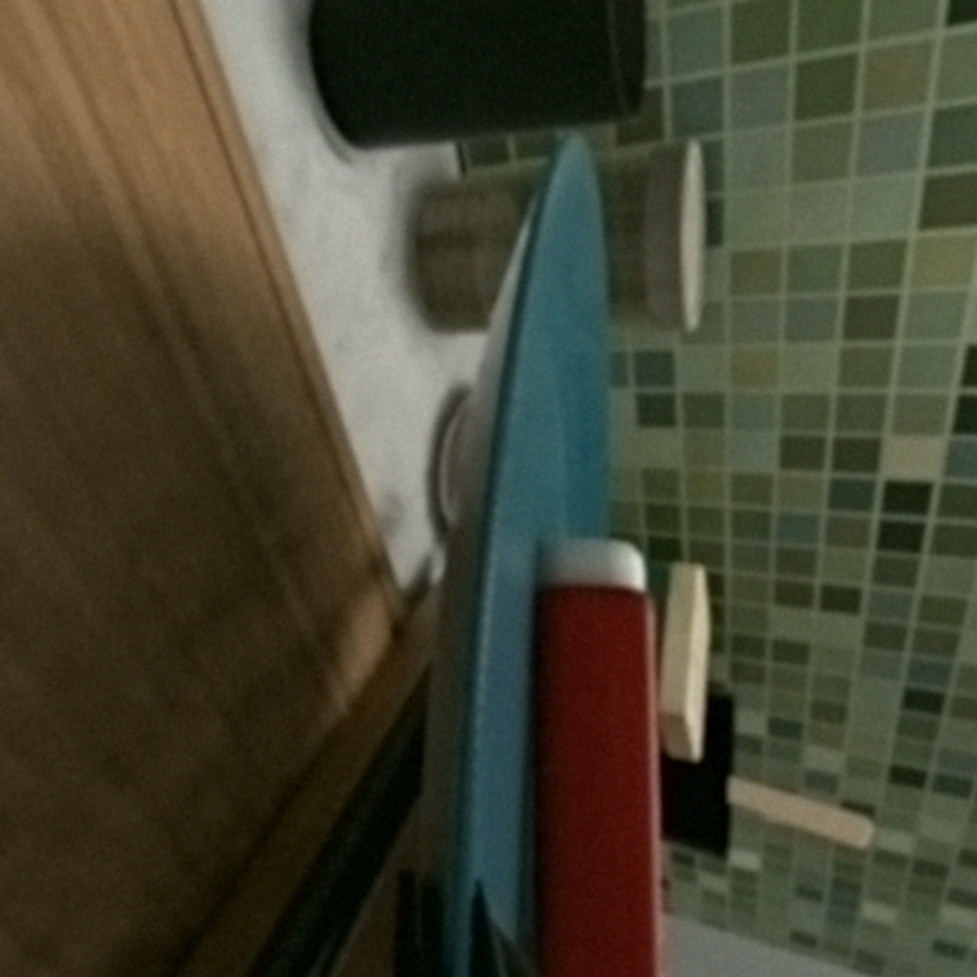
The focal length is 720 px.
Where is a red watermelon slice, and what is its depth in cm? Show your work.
Location: (599, 639)
Edge pixels: (531, 814), (657, 814)
Apparent span = 657 - 531 = 126 px
Actual span ≈ 3.1 cm
Depth = focal length * actual span / apparent span = 720 * 3.1 / 126 = 17.7 cm
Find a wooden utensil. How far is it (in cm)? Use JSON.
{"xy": [839, 829], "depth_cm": 60.5}
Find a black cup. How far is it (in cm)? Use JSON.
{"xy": [419, 30], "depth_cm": 29.9}
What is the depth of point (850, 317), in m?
0.446
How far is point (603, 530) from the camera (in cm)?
30.6
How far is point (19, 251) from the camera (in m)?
0.189
